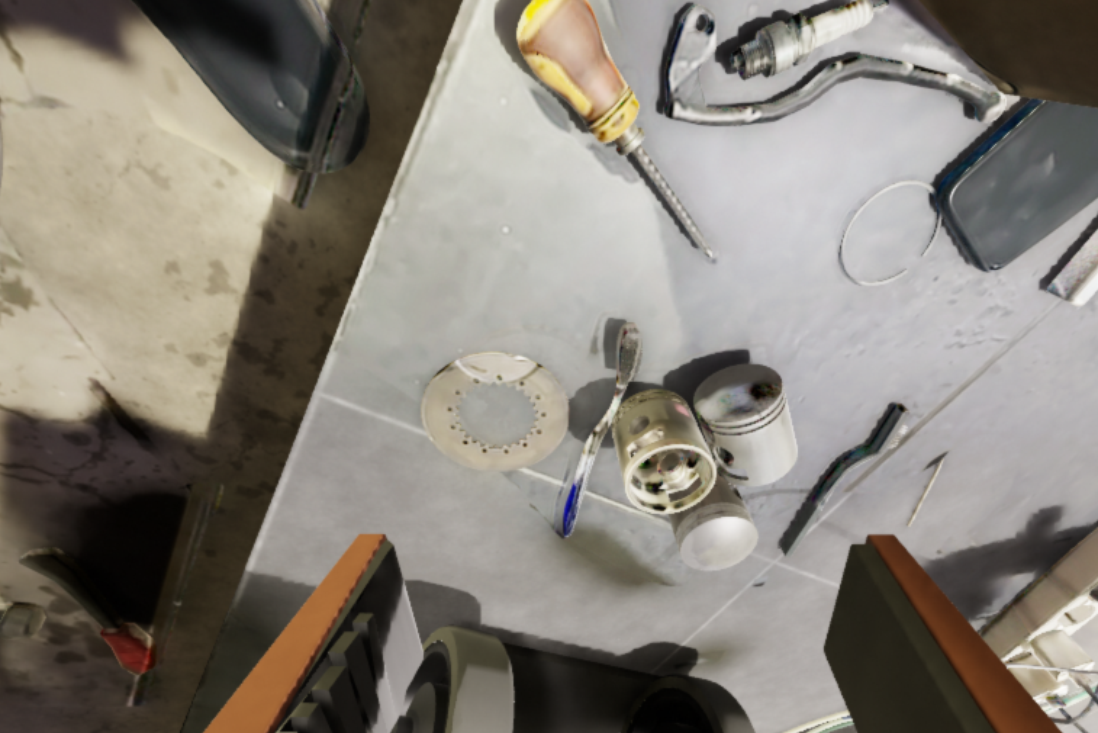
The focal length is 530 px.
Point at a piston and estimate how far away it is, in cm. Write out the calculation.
Location: (669, 468)
Edge pixels: (641, 392), (681, 510)
Size in the image = √((681 - 641)² + (510 - 392)²) = 125 px
Physical size ≈ 8.1 cm
Depth = focal length · physical size / size in the image = 530 · 8.1 / 125 = 34.3 cm
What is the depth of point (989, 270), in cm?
33.2
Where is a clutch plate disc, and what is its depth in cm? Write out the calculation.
Location: (489, 367)
Edge pixels: (420, 411), (569, 411)
Size in the image = 569 - 420 = 149 px
Physical size ≈ 9.7 cm
Depth = focal length · physical size / size in the image = 530 · 9.7 / 149 = 34.5 cm
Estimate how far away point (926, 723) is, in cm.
6.5
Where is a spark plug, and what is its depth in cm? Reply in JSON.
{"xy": [760, 54], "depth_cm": 24.1}
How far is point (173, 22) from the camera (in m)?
0.330
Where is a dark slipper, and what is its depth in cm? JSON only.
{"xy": [248, 28], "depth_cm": 33.8}
